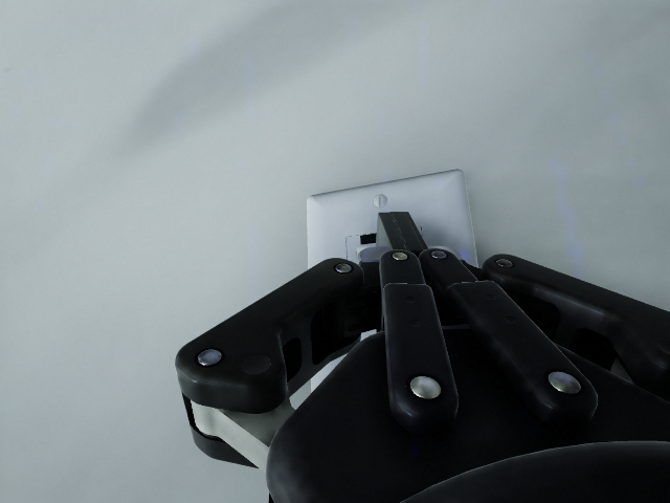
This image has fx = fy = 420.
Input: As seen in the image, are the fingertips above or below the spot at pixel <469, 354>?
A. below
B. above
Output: B. above
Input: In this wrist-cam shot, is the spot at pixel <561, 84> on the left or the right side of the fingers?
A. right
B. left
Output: A. right
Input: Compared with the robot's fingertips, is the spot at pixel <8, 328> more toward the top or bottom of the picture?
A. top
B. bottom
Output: B. bottom
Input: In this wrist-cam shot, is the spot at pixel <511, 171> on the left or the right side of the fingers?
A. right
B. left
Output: A. right
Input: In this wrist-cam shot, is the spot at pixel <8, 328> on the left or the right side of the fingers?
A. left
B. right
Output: A. left
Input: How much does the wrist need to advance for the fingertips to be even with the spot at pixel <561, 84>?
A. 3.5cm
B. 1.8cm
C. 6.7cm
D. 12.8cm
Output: A. 3.5cm
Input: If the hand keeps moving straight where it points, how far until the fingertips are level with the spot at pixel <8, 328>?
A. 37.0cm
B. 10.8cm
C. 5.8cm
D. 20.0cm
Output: C. 5.8cm
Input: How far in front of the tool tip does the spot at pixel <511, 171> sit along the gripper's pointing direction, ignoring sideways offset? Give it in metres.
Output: 0.016m
